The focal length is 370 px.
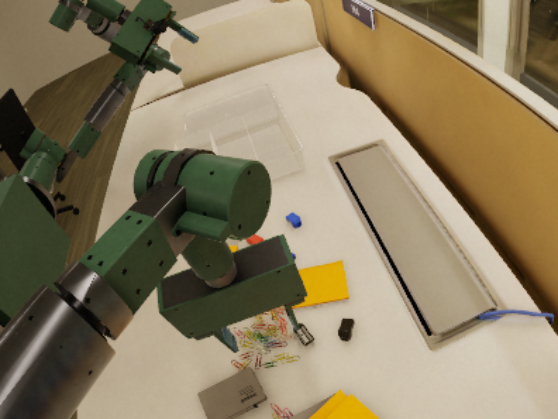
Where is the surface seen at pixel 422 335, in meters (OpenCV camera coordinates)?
(0.206, 0.188, 0.491)

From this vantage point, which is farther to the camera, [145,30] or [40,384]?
[145,30]

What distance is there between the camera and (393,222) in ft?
2.14

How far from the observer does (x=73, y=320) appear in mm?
165

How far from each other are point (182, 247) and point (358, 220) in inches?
19.07

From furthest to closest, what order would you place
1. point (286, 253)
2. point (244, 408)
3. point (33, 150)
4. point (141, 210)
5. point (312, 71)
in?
point (312, 71) → point (33, 150) → point (244, 408) → point (286, 253) → point (141, 210)

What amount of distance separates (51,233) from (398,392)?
70.7 centimetres

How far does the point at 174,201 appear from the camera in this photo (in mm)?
232

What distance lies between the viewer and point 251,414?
481 mm

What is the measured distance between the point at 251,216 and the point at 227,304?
17.0 cm

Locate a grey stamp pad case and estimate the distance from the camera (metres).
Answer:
(245, 395), 0.491 metres

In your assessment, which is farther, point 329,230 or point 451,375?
point 329,230

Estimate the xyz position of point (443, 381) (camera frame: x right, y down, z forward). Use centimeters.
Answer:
(21.8, 24.2, 43.4)

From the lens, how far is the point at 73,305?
0.18m

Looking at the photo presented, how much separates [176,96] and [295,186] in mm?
782

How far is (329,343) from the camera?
0.53 metres

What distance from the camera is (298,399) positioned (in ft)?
1.57

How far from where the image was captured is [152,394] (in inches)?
21.18
